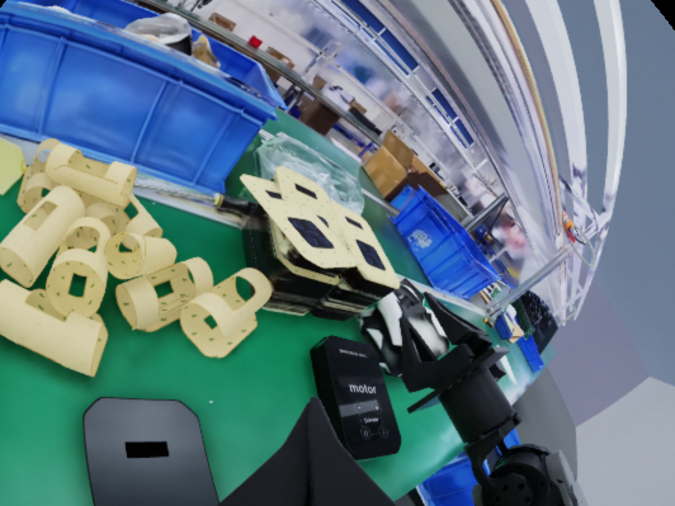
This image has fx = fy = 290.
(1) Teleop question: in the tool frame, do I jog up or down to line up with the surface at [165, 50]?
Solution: up
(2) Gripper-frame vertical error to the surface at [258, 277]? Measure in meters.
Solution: down: 0.017
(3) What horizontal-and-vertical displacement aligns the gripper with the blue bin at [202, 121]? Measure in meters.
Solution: left: 0.161, up: 0.171
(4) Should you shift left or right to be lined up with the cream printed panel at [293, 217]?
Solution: left
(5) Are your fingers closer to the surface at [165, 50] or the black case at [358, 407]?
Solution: black case at [358, 407]
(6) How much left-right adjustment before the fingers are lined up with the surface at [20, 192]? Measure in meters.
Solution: left: 0.316
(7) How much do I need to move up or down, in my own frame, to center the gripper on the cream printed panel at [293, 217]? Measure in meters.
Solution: up: 0.043
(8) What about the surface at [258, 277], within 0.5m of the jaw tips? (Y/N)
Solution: Y
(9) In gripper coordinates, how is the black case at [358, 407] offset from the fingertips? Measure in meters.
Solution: right: 0.038, down: 0.143, forward: 0.144
